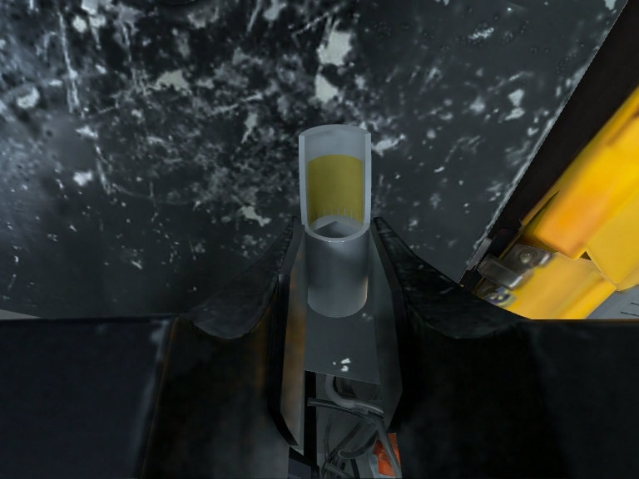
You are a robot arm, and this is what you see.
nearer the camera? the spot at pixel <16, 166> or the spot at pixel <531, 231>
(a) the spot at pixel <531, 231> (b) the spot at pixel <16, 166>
(b)

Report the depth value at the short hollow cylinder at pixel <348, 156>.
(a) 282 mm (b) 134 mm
(b)

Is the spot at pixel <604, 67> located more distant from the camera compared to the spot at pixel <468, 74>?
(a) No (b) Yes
(b)

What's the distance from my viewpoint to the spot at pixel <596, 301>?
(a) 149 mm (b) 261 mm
(b)

